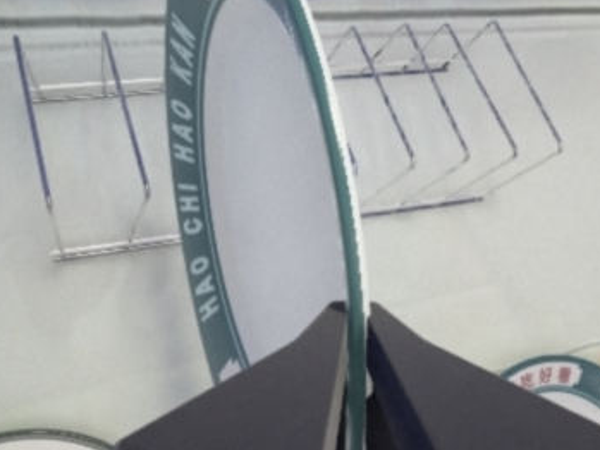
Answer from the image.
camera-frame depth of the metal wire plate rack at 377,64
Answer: 0.465 m
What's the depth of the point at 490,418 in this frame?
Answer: 0.064 m
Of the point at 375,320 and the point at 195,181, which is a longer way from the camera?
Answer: the point at 195,181
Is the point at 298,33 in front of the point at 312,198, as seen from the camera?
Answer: yes
